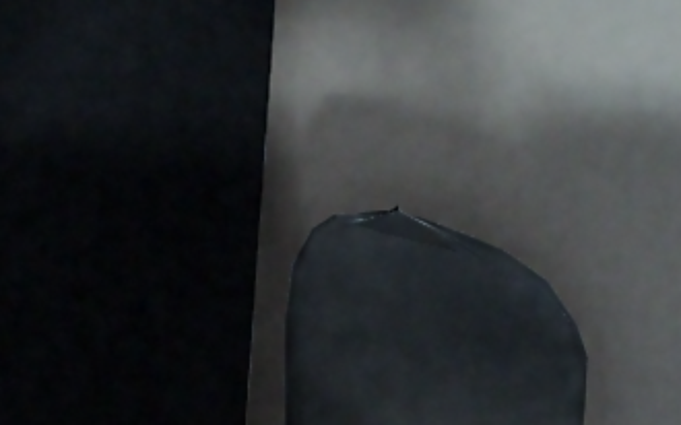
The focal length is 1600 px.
The camera is separated from the spot at pixel 333,209 by 5.4 inches.
The estimated distance from the spot at pixel 576,104 to the spot at pixel 44,372 is 2.0 inches.
From the look of it, the spot at pixel 576,104 is 5.3 inches from the camera.
The camera is separated from the spot at pixel 44,372 by 5.3 inches.
The distance separating the spot at pixel 73,250 and the spot at pixel 333,209 is roughly 0.9 inches.
